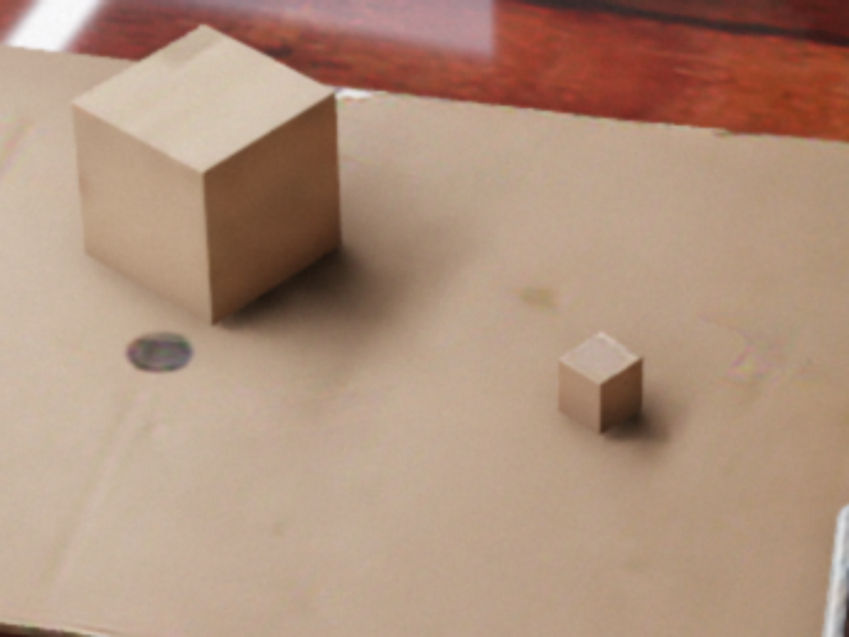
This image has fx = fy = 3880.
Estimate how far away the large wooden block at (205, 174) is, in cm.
130.2
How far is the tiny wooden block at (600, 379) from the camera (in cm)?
119.1
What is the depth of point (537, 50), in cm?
135.4
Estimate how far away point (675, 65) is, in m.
1.345
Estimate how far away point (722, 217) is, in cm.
126.7
